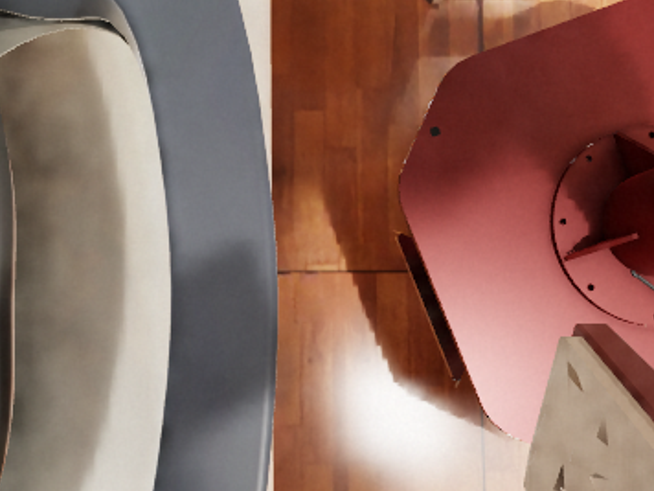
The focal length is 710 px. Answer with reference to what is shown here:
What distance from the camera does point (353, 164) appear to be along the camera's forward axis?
1158 millimetres

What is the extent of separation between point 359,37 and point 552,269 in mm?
498

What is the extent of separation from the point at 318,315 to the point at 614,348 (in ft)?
3.429

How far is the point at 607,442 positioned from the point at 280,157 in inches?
42.76

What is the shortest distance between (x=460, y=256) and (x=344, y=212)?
0.272 meters

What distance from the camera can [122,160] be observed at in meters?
0.204

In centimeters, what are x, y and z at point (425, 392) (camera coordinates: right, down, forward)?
(14.9, 22.8, 112.8)

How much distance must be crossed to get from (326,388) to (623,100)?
1.854ft

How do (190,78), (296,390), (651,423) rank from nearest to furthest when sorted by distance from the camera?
(651,423), (190,78), (296,390)

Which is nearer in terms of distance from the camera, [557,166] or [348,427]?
[557,166]

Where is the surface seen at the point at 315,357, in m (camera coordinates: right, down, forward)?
(-0.020, 0.174, 1.109)

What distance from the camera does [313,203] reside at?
3.741 feet

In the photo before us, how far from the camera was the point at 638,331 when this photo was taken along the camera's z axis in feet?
3.089

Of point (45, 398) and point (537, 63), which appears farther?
point (537, 63)

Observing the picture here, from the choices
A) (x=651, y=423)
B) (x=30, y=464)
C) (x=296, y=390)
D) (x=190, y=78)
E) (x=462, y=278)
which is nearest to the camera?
(x=651, y=423)

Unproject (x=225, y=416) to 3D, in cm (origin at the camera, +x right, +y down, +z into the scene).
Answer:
(-1.8, 3.1, 12.5)

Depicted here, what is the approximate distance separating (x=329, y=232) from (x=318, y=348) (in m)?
0.182

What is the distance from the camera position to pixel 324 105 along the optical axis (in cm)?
116.3

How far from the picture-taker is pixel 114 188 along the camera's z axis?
0.203 meters

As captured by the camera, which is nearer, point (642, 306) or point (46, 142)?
point (46, 142)

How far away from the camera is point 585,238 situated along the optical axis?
0.936 metres

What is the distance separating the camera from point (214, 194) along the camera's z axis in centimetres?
13.0

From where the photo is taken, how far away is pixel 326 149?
3.788 feet
